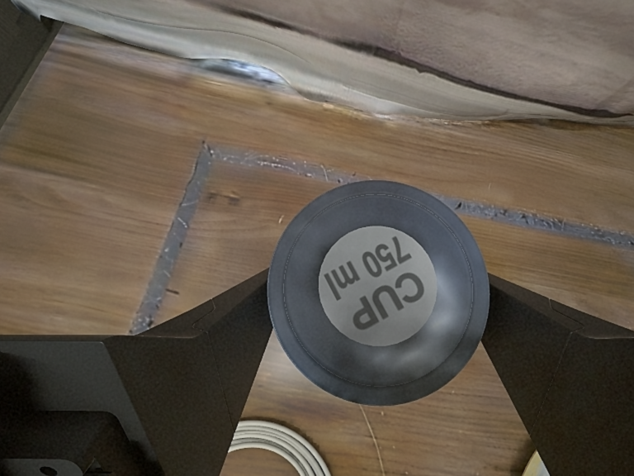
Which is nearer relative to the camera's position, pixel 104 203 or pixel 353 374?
pixel 353 374

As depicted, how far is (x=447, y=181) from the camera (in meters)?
0.304

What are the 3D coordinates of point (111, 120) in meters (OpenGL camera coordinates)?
(-0.226, 0.133, -0.332)

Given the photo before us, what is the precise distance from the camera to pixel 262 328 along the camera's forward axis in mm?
94

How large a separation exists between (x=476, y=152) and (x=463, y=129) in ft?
0.115

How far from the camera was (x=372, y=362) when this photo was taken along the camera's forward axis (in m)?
0.079

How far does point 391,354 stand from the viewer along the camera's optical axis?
0.078m

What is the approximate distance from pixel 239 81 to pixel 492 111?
1.016 feet

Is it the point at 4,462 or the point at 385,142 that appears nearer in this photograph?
the point at 4,462

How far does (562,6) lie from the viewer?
0.206 metres

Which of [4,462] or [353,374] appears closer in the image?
[4,462]

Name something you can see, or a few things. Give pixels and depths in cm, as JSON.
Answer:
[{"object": "white coiled cord", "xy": [286, 437], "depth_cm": 24.7}]

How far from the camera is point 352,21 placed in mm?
275

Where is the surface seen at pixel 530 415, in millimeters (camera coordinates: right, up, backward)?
(61, -50, -68)

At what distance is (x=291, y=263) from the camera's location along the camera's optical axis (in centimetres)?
8.9

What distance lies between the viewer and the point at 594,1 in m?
0.196

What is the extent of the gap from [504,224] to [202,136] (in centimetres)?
36.9
